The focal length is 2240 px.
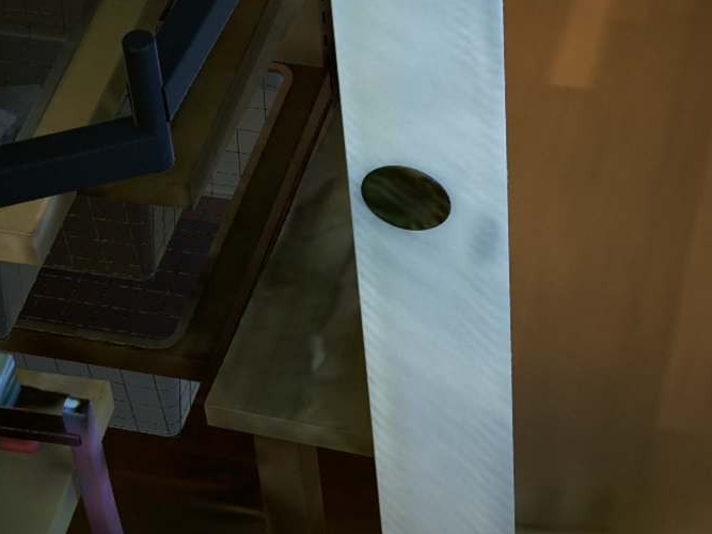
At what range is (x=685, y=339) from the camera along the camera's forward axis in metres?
1.58

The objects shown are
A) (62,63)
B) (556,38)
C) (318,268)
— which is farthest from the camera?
(318,268)

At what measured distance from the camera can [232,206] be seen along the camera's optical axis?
229.7cm

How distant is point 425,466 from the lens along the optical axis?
1760 mm

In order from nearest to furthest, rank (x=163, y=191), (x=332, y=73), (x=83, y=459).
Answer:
(x=83, y=459)
(x=163, y=191)
(x=332, y=73)

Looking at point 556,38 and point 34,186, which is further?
point 556,38

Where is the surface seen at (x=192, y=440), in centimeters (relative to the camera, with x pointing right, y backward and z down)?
(-19.4, -267.0, 20.6)

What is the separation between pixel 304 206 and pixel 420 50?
2.523 ft

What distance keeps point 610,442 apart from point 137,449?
1.08 metres

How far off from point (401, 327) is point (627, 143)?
0.878ft

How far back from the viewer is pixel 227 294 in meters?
2.21

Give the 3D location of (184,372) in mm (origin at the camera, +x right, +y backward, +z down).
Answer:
(-166, -2174, 102)

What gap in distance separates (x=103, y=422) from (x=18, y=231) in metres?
0.15

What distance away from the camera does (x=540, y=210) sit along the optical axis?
1522 mm

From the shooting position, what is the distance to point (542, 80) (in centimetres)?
143.5

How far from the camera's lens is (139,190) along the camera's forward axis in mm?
2013

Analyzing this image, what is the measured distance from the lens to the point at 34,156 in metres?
1.07

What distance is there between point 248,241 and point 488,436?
608 mm

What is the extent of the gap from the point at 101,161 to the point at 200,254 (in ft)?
4.69

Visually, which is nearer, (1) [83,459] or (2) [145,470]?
(1) [83,459]

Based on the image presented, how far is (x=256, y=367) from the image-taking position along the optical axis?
2060 millimetres

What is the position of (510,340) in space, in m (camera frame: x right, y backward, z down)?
(0.112, -1.626, 0.053)
